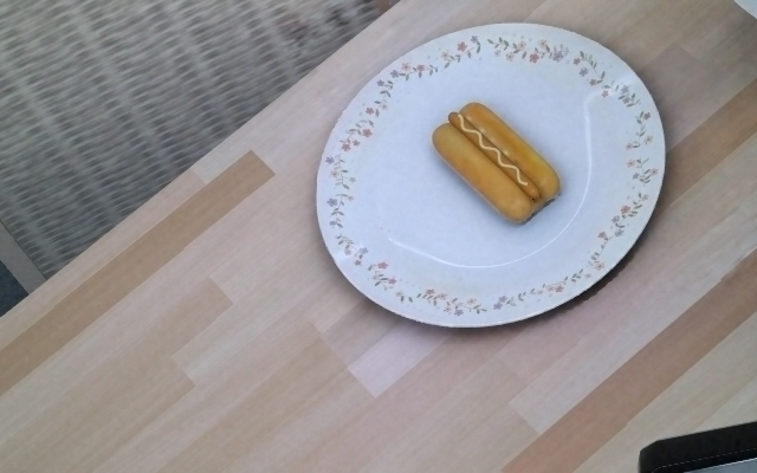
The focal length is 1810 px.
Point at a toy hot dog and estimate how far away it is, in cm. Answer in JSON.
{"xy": [509, 166], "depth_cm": 126.8}
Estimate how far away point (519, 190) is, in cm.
126.0
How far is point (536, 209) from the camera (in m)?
1.268
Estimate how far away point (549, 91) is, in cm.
132.5
